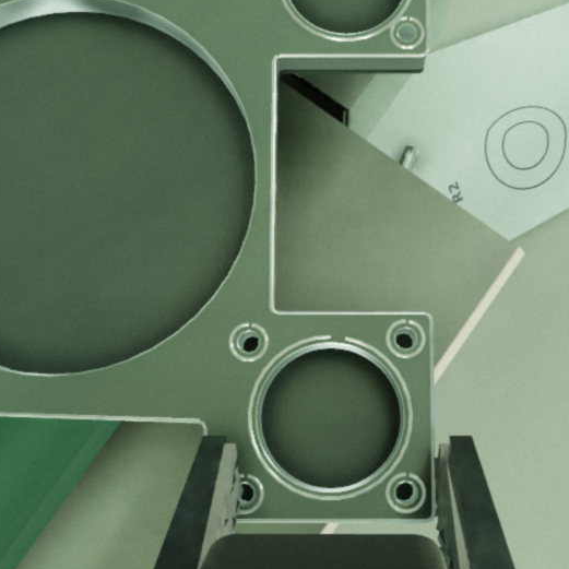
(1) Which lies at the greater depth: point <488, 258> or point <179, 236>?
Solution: Point <488, 258>.
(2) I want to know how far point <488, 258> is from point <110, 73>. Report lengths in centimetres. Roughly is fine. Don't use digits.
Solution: Ten centimetres.
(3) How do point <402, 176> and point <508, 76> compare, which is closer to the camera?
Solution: Point <402, 176>.
